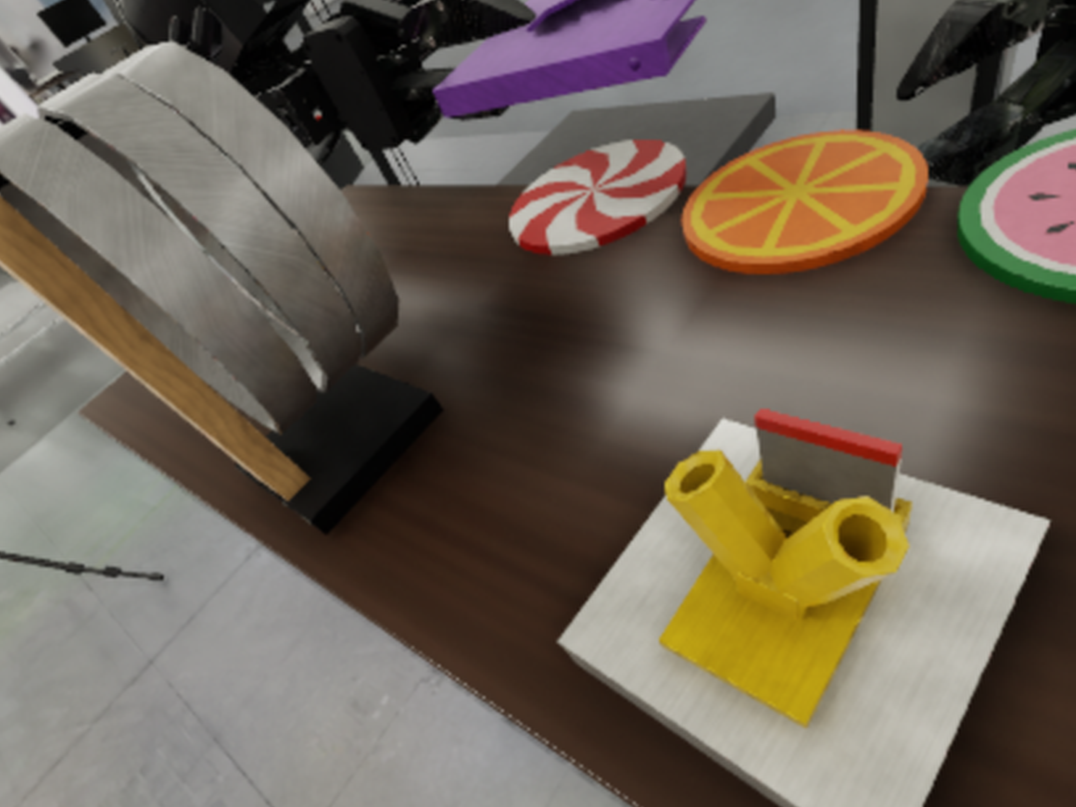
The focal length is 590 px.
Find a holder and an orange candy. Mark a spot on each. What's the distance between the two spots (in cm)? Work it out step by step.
Holder: at (792, 568), depth ≈ 15.8 cm
Orange candy: at (729, 217), depth ≈ 34.9 cm
Difference across the image ≈ 18.3 cm
Depth difference = 34.9 - 15.8 = 19.1 cm
Distance = √(difference across the image² + depth difference²) = √(18.3² + 19.1²) = 26.5 cm
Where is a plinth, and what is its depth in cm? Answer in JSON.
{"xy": [956, 581], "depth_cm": 17.3}
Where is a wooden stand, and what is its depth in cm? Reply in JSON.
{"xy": [312, 447], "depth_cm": 33.4}
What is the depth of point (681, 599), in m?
0.198
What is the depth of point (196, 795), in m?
1.307
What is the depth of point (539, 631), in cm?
23.4
